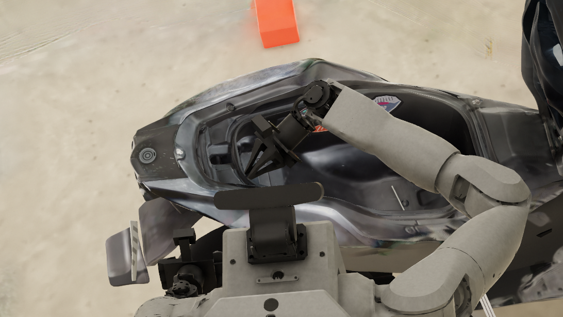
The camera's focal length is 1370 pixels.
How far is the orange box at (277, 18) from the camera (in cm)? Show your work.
True size ≈ 11.7 cm
Opposite edges: (257, 22), (295, 16)
Size in pixels = sqrt((295 - 257)^2 + (22 - 16)^2) = 38 px
Distance from the camera = focal length * true size / size in pixels = 1370 * 11.7 / 38 = 421.8 cm
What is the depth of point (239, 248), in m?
2.244
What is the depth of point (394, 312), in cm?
221.9
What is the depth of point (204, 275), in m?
2.788
